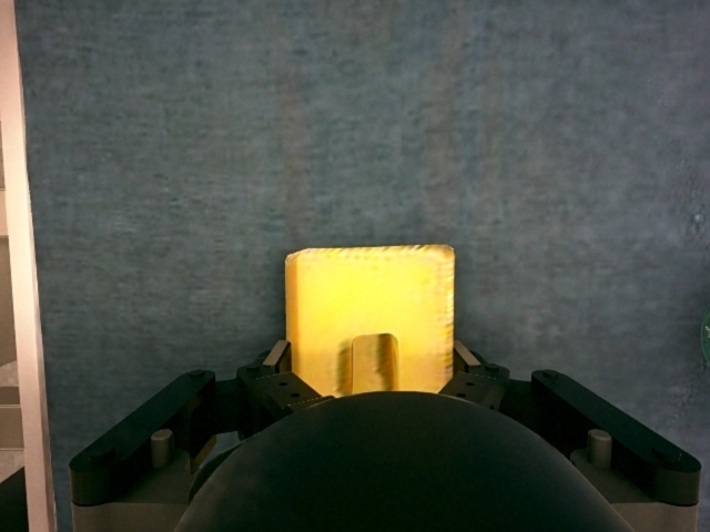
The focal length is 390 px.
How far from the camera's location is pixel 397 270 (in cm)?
15.9

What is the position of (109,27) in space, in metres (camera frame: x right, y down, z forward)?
(-0.116, -0.113, 0.183)

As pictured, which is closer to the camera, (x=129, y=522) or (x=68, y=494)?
(x=129, y=522)

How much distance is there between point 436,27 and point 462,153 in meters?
0.060

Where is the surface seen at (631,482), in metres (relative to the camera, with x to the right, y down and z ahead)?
(0.063, 0.049, 0.088)

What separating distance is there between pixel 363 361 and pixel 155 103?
0.518 ft

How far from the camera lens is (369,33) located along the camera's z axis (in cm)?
18.4

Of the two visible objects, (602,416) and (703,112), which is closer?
(602,416)

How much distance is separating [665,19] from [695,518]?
0.701 ft

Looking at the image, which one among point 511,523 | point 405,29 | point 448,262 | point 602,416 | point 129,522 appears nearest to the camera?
point 511,523

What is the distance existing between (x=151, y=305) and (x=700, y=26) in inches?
11.79

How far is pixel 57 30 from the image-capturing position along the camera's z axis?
0.183m

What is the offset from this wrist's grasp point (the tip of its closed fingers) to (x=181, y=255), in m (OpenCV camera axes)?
(-0.093, -0.050, 0.007)

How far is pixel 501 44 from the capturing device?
0.185 m

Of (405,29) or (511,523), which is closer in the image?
(511,523)

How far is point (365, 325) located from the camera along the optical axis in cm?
16.2

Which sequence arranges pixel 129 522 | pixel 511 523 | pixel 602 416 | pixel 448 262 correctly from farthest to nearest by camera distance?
pixel 448 262, pixel 602 416, pixel 129 522, pixel 511 523

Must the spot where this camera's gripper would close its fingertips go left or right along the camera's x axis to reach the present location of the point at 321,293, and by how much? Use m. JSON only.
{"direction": "left", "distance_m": 0.020}

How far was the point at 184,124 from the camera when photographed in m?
0.187

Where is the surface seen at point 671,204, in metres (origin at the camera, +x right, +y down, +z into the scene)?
(0.157, -0.031, 0.193)

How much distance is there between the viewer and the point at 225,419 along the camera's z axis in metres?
0.132

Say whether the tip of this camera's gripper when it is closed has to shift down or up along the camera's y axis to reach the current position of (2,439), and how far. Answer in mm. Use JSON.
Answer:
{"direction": "down", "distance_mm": 61}

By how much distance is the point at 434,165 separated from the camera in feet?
0.623

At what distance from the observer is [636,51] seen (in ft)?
0.610

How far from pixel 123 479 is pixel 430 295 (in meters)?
0.116

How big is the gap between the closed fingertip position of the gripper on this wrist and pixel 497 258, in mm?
82

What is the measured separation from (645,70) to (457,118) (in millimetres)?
93
